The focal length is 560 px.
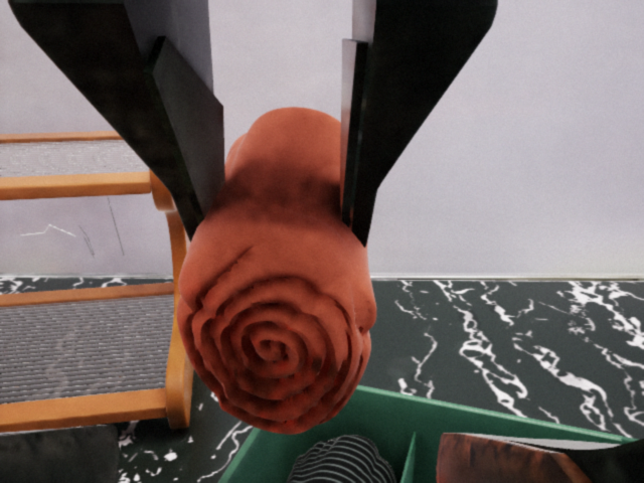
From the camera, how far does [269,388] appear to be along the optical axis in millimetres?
133

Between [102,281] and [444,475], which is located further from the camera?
[102,281]

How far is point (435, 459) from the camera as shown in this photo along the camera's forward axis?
0.868ft

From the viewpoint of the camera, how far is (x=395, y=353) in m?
0.451

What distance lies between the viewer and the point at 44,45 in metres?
0.101

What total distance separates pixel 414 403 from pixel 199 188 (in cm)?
17.1

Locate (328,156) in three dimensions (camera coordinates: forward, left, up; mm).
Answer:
(166, -2, 25)

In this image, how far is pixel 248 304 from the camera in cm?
11.4

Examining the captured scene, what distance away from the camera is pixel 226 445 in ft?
1.158

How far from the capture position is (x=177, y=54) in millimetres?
116

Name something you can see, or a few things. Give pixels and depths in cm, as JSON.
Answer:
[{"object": "orange rolled cloth", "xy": [296, 331], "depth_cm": 11.6}]

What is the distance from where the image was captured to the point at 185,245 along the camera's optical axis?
1.401ft

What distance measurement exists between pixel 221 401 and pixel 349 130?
7.3cm

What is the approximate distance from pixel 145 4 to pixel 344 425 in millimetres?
222

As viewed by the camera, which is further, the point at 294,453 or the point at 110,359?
the point at 110,359

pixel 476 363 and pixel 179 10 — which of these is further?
pixel 476 363

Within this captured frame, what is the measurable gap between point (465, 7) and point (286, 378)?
0.087m

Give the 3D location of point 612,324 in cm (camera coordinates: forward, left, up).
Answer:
(49.4, -25.8, -7.4)
